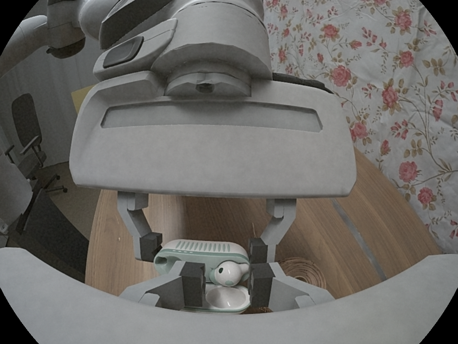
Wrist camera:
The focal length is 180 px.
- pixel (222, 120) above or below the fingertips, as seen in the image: above
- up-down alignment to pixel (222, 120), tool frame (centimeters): up 8.4
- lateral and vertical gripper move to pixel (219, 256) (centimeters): left 0.4 / up 0.5
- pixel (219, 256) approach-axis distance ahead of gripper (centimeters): 1.1
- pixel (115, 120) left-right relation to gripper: left
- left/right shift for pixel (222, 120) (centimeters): left 0.2
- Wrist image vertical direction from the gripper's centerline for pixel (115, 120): up
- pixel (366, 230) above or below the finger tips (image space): above
